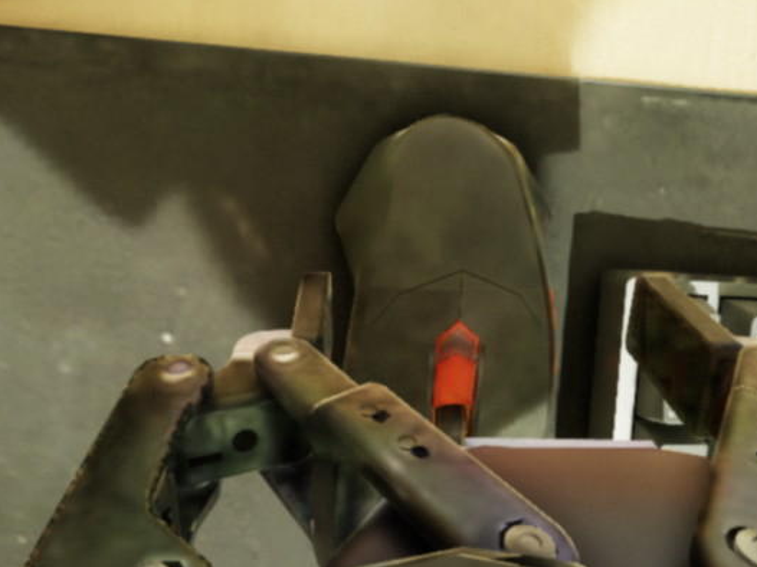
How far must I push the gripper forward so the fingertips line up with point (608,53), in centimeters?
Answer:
About 6.5 centimeters.
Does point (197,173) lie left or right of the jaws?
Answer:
Left!
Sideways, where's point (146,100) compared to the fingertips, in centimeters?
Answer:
Estimate: 10.4 centimeters left.
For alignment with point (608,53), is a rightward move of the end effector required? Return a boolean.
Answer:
true
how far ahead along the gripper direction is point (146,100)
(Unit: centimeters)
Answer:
5.4 centimeters from the fingertips.
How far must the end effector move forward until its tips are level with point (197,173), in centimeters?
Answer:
Around 4.8 centimeters forward.
